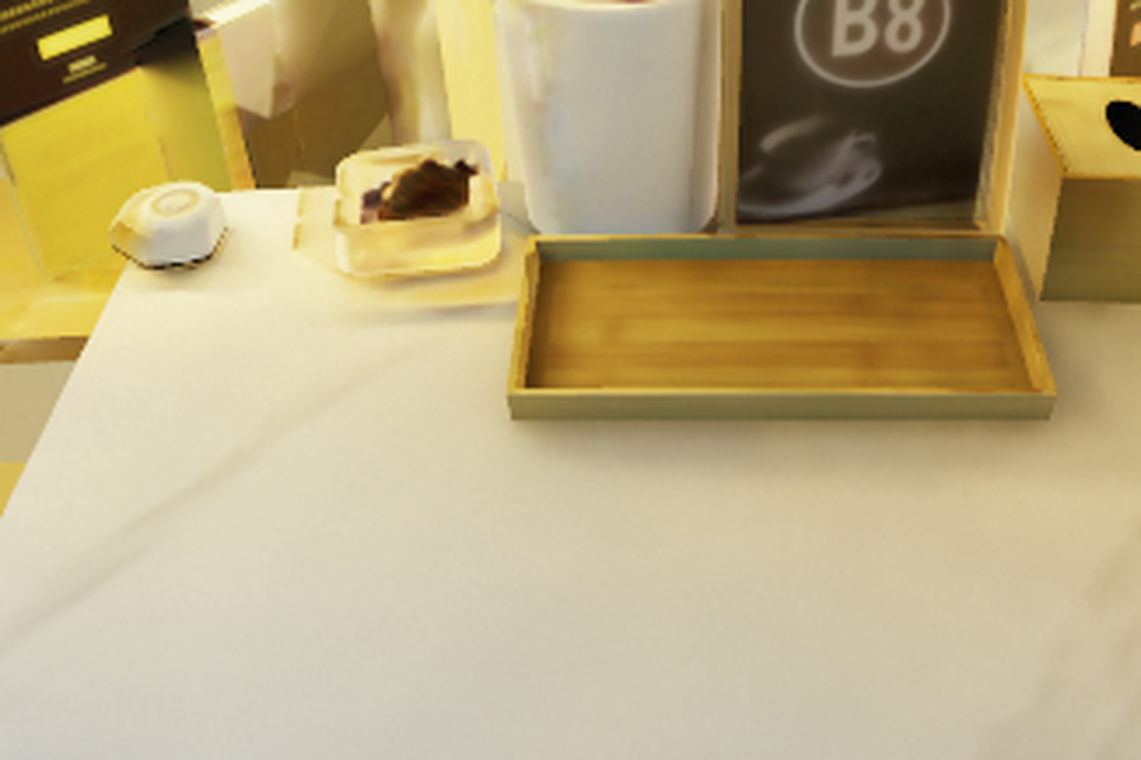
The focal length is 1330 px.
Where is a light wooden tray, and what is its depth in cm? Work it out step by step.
Pixel: (855, 344)
Edges: (515, 327), (1035, 327)
Span in pixels = 1035 - 515 = 520 px
Physical span ~ 28.3 cm
Depth = focal length * physical span / span in pixels = 1330 * 28.3 / 520 = 72.4 cm
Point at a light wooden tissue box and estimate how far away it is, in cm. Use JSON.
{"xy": [1083, 173], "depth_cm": 64.0}
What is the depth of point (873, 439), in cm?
63.4
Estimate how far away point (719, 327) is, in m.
0.703
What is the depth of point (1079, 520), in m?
0.578
